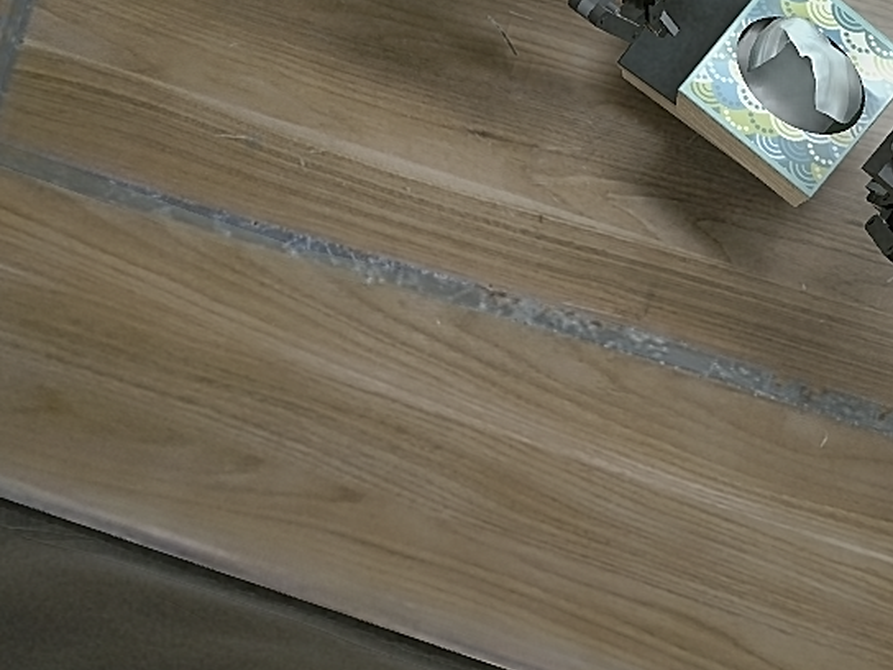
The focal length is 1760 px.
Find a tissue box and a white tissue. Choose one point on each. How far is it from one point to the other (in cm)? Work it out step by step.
Tissue box: pixel (760, 115), depth ≈ 113.3 cm
White tissue: pixel (829, 92), depth ≈ 110.6 cm
Gap across the image ≈ 4.2 cm
Depth gap = 113.3 - 110.6 = 2.7 cm
Distance = √(gap across the image² + depth gap²) = √(4.2² + 2.7²) = 5.0 cm
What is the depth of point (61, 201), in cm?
138.4
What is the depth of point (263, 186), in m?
1.37
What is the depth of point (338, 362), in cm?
136.1
